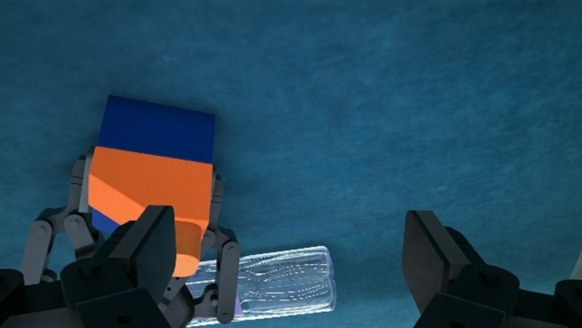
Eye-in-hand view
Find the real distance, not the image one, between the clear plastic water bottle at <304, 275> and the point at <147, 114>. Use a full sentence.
The clear plastic water bottle at <304, 275> and the point at <147, 114> are 208mm apart.
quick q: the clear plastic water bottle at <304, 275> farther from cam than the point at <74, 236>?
Yes
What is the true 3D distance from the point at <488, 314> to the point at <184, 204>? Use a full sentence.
The real-world distance between the point at <488, 314> and the point at <184, 204> is approximately 199mm.
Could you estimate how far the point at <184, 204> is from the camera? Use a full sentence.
The image puts the point at <184, 204> at a depth of 263mm.
